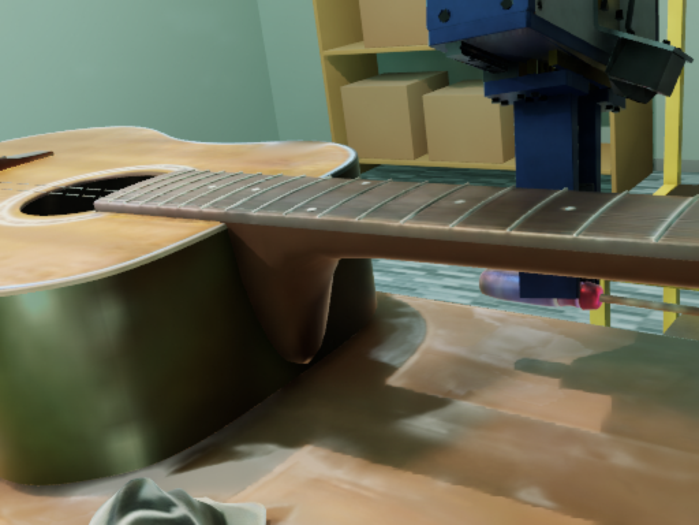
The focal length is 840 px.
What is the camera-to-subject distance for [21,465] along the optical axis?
34.6 centimetres

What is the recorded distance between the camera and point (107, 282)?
0.322 metres

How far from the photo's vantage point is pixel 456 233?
0.964 feet

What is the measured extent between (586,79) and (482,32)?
6.5 centimetres

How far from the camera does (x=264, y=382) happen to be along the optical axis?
0.389 metres

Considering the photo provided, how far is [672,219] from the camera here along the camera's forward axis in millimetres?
267

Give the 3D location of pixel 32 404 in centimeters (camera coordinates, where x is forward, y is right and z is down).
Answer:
(33.3, -12.5, 5.6)

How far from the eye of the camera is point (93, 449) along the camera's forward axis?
34.1 centimetres

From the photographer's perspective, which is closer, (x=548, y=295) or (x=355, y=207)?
(x=355, y=207)

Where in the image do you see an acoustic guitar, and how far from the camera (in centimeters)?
[144,265], 33.0 centimeters

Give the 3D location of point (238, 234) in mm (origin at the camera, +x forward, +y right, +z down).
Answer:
(358, -47, -12)

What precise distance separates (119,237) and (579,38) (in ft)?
0.687

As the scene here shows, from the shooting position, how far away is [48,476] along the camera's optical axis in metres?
0.345

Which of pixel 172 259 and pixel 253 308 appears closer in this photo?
pixel 172 259

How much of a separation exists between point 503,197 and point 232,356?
0.452 feet

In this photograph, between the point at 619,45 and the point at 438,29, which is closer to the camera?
the point at 438,29

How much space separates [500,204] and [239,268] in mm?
121

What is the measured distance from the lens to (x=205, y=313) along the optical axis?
1.165ft
